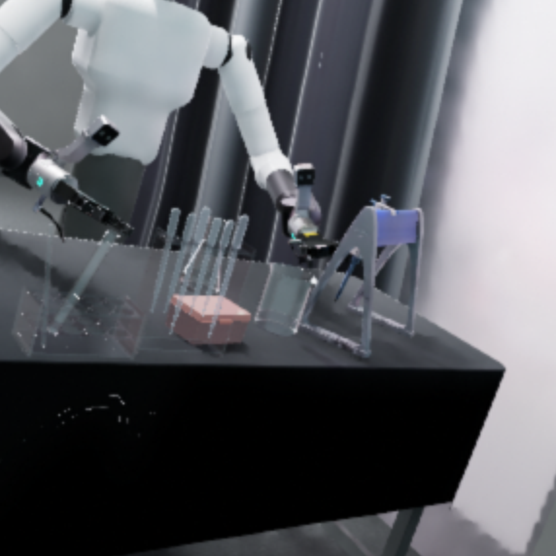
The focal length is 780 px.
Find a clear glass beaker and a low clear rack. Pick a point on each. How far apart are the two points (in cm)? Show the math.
Clear glass beaker: at (282, 280), depth ≈ 143.4 cm
Low clear rack: at (104, 347), depth ≈ 113.9 cm
Difference in the image plane ≈ 26.3 cm
Depth difference = 143.4 − 113.9 = 29.5 cm
Total distance = √(difference in the image plane² + depth difference²) = √(26.3² + 29.5²) = 39.5 cm
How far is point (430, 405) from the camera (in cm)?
162.0
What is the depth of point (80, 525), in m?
1.19
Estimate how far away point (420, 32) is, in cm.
237.9
